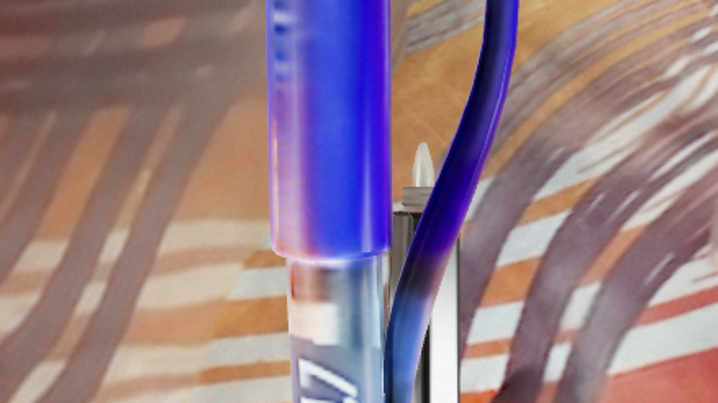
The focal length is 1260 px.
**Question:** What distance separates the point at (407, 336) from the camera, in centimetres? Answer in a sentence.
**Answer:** Seen from the camera, the point at (407, 336) lies at a depth of 10.7 cm.

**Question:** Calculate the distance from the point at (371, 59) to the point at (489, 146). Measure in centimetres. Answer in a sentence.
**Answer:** The point at (489, 146) lies at a distance from the point at (371, 59) of about 1.2 cm.

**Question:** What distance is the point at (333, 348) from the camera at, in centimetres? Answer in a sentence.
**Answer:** The range from the camera to the point at (333, 348) is 10.6 cm.

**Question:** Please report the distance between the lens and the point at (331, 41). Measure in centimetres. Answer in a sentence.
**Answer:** The photo places the point at (331, 41) at a depth of 10.1 cm.

